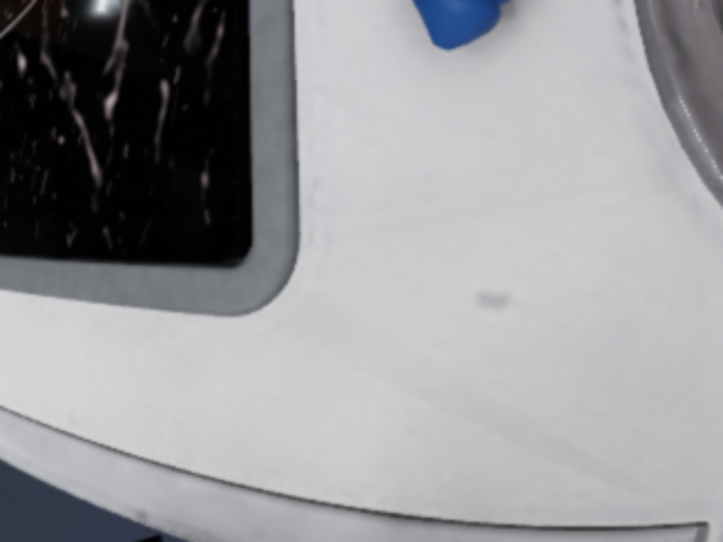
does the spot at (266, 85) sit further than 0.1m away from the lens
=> Nope.
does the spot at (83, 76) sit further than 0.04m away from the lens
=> Yep.
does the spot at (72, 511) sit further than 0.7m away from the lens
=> Yep.
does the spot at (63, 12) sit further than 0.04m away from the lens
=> Yep.
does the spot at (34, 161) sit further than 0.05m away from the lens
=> Yep.
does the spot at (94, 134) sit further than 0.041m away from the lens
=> Yep.
